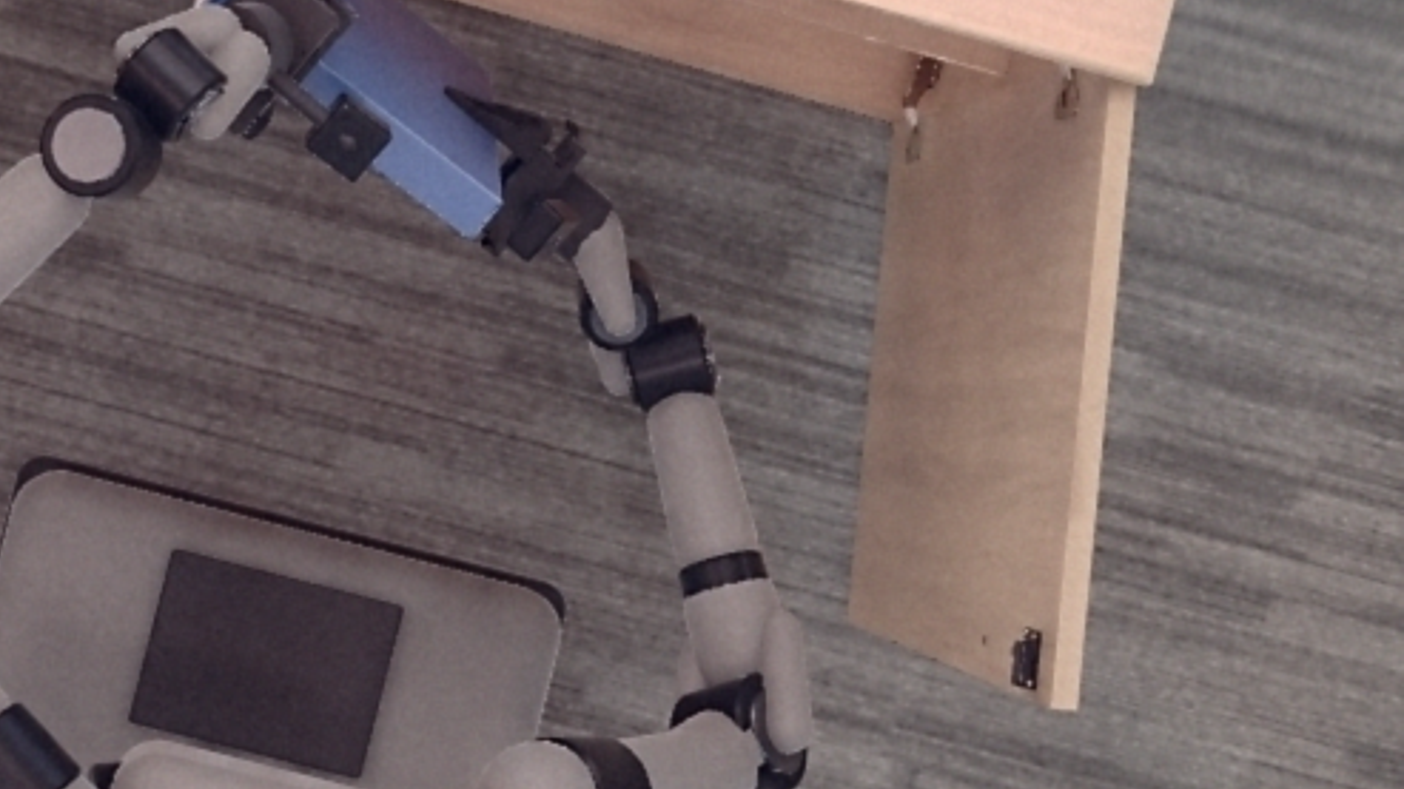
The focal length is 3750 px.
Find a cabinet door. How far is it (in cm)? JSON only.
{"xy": [1026, 163], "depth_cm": 271.8}
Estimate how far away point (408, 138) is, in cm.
250.1
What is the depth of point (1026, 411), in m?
2.640
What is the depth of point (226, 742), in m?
3.110
